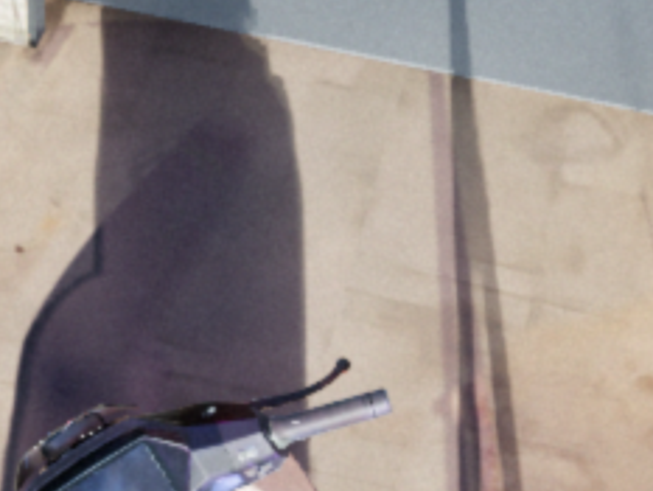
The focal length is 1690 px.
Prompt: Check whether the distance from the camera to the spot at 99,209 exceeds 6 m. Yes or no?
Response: No.

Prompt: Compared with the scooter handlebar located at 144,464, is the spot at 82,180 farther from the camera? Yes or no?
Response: Yes.

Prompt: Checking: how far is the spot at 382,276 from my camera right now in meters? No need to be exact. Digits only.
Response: 3.8

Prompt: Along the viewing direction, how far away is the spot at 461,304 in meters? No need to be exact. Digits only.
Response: 3.7

